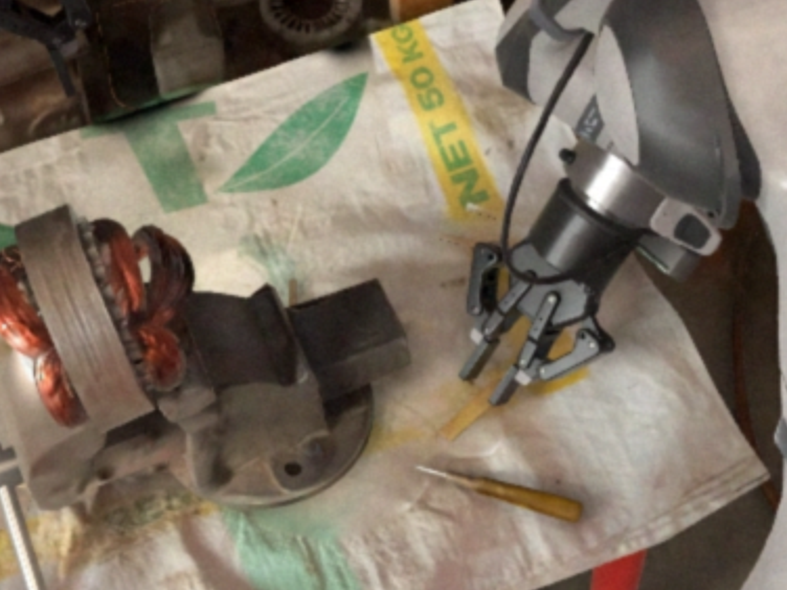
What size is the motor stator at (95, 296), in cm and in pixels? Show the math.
Actual span ≈ 13.4 cm
Endpoints: (45, 213), (151, 388)
Span in pixels = √((151 − 45)² + (388 − 213)²) = 205 px
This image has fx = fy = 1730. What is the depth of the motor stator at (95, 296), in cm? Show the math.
Depth = focal length × actual span / span in pixels = 1730 × 13.4 / 205 = 113.1 cm
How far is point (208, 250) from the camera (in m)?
1.442
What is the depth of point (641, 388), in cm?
138.5
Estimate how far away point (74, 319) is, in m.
1.086
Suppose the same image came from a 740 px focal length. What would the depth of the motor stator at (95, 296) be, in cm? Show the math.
Depth = focal length × actual span / span in pixels = 740 × 13.4 / 205 = 48.4 cm
